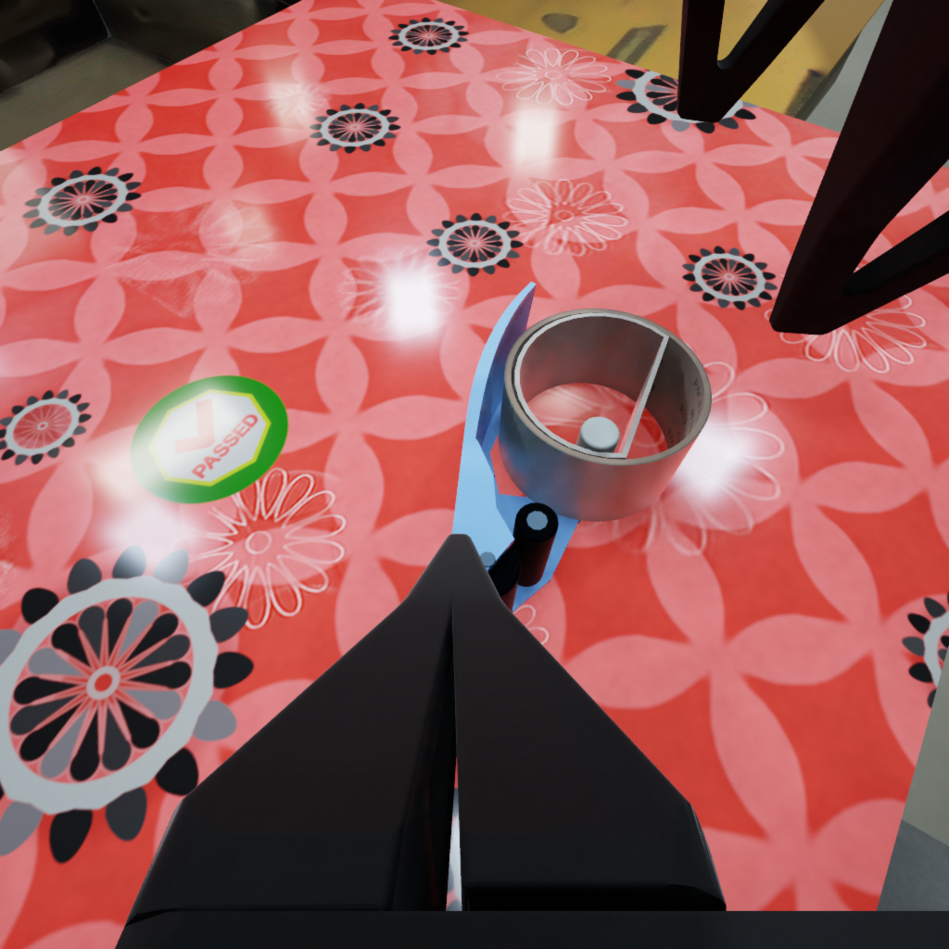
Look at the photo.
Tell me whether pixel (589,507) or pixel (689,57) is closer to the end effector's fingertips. pixel (589,507)
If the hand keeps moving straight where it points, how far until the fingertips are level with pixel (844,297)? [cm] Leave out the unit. 2.8
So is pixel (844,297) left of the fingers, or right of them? right
